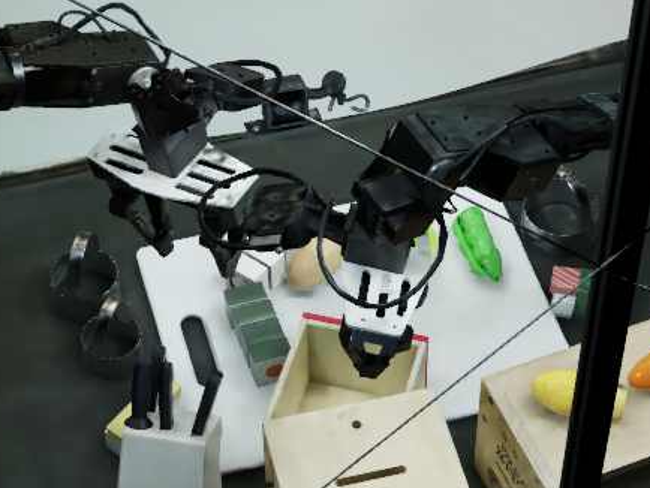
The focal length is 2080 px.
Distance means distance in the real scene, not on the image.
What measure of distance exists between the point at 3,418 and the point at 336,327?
31.7cm

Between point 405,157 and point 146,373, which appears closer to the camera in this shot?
point 405,157

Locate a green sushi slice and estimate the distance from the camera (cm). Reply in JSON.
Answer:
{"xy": [273, 333], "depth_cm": 189.9}

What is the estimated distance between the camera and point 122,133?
68.66 inches

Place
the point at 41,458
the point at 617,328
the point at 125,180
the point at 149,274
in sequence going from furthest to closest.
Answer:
the point at 149,274, the point at 41,458, the point at 125,180, the point at 617,328

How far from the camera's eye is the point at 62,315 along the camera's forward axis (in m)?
1.968

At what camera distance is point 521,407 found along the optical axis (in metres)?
1.740

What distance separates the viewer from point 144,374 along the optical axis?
170.8 cm

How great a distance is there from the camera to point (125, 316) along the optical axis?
192.8 centimetres

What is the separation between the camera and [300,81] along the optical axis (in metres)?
2.102

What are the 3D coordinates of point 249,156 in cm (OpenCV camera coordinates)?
(-7.6, -8.8, 210.3)

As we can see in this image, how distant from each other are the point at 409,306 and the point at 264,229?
12.1cm

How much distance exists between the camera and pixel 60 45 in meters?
1.593

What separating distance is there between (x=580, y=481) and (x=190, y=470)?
0.467 meters

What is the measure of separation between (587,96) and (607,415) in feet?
1.253

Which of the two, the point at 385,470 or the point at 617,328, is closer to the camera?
the point at 617,328

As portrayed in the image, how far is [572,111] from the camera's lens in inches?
62.13

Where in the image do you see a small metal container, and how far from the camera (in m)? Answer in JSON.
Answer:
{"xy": [117, 367], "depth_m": 1.905}

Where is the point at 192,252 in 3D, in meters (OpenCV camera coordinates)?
(-0.128, 0.008, 2.010)
